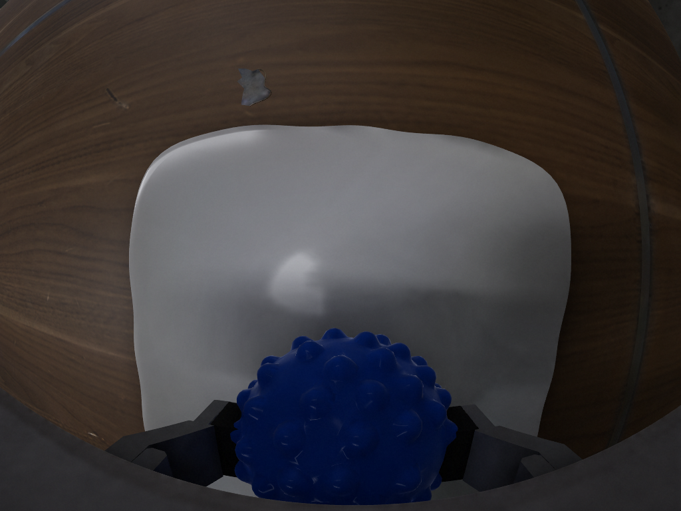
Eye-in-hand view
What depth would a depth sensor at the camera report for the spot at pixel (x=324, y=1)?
0.138 m.
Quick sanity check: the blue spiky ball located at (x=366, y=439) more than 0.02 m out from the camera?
Yes.
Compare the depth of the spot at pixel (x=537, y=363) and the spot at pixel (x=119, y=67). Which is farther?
The spot at pixel (x=119, y=67).
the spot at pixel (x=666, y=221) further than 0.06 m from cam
Yes.
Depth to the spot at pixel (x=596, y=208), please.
0.134 m.
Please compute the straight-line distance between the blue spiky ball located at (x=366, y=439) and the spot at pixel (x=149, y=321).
0.122 m.
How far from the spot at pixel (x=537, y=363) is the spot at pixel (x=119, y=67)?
0.317 m.
